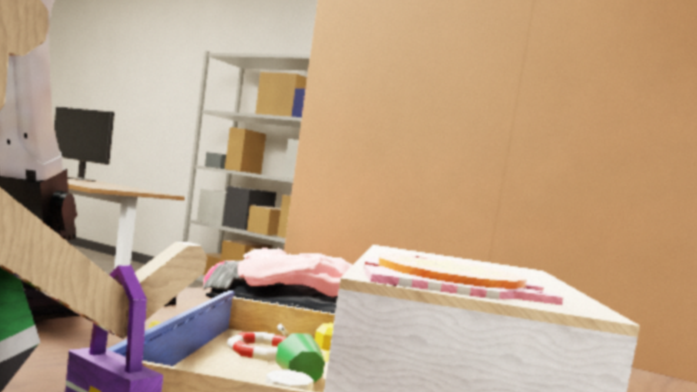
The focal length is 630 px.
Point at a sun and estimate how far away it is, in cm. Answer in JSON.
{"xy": [500, 276], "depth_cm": 46.6}
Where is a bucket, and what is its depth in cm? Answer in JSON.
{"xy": [306, 359], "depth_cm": 57.5}
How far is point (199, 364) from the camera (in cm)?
60.1
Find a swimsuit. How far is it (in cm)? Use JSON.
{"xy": [371, 263], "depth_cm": 49.1}
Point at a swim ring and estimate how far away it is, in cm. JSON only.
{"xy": [248, 342], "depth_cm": 69.1}
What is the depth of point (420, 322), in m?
0.423
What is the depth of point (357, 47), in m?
1.119
